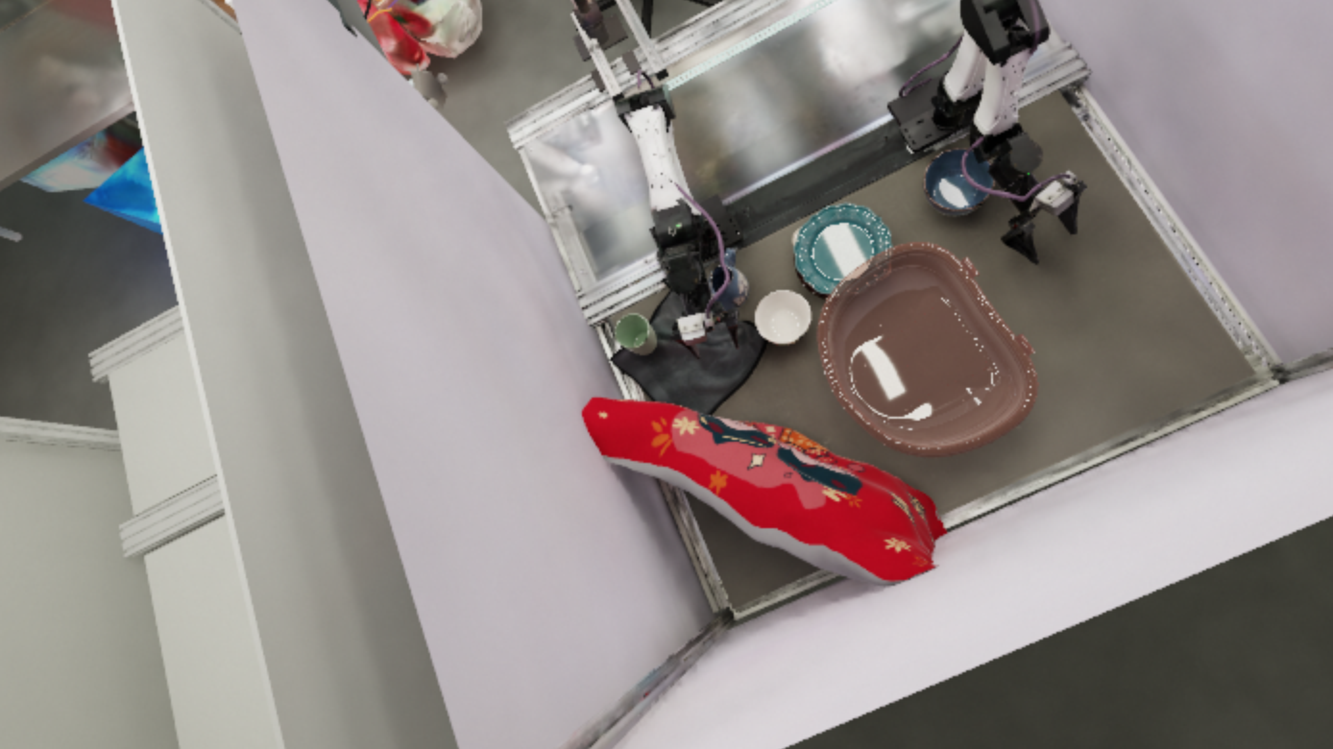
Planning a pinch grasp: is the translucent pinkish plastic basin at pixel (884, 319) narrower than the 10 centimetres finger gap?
No.

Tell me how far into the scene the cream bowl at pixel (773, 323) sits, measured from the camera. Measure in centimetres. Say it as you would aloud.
One hundred forty-four centimetres.

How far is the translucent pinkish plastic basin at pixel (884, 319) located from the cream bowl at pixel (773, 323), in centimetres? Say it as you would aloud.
Twenty-four centimetres.

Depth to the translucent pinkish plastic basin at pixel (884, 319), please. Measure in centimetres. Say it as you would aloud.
One hundred forty centimetres.

